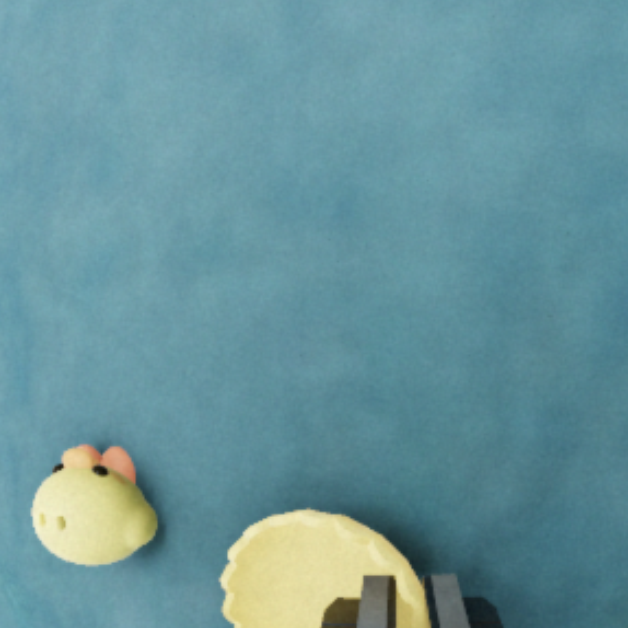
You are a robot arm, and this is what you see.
At what distance from the camera does the spot at (204,160) appear? Estimated at 17 cm.
At what distance from the camera does the yellow animal toy at (99,499) appear? Estimated at 17 cm.
At what distance from the camera does the spot at (589,276) appear? Estimated at 12 cm.
At what distance from the camera does the spot at (226,419) appear? Estimated at 17 cm.
At what distance from the camera does the spot at (147,489) appear? Estimated at 18 cm.
At what distance from the camera does the spot at (141,405) appear? Estimated at 18 cm.
Tell me how far into the scene the spot at (478,110) sits, measured from the camera. 13 cm.
